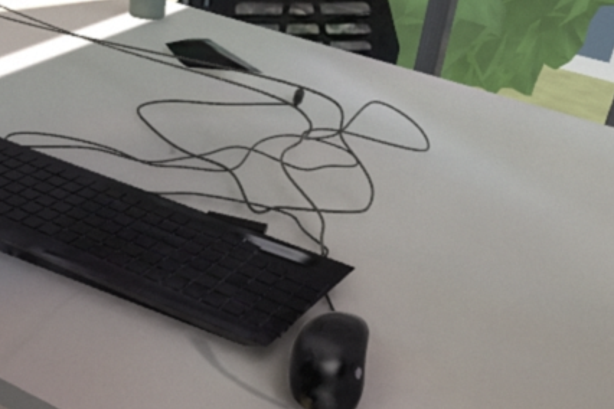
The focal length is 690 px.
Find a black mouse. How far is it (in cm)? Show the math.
Location: (337, 346)
Edges: (288, 359), (364, 367)
Apparent size = √((364 - 288)² + (367 - 359)²) = 76 px
Real size ≈ 5.6 cm
Distance from the camera = focal length × real size / apparent size = 690 × 5.6 / 76 = 50.8 cm
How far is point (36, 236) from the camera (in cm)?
59.9
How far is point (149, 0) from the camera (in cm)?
133.2
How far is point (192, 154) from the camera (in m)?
0.82
